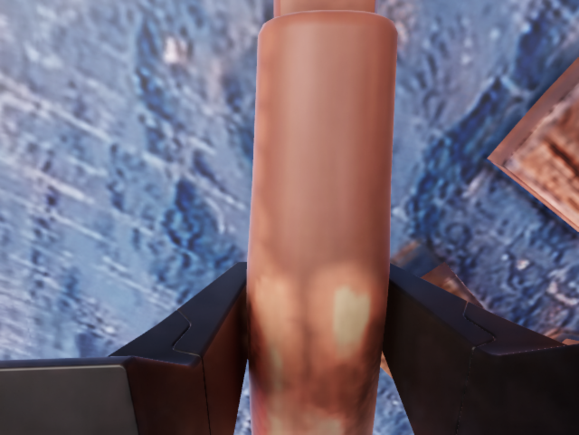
Query: How far does the chisel near x=305, y=93 lie from the point of view of this shot? Roughly is fine.
Result: 7cm
Query: Where along the depth axis is the surface at x=370, y=102, counting from the camera? Roughly is fine.
Result: 7cm
Query: How far from the camera would you say the surface at x=317, y=177 is? Roughly is fine.
Result: 7cm
Query: Need depth of the surface at x=323, y=317 from the camera. Roughly is fine.
Result: 8cm
Query: How far into the scene is the surface at x=289, y=36, counting from the camera? Roughly is fine.
Result: 7cm
Query: what is distance of the surface at x=275, y=236 to the camera
Roughly is fine.
Result: 8cm
Query: Based on this photo, what's the distance between the surface at x=275, y=118 and the surface at x=275, y=236? Roughly is fine.
Result: 2cm
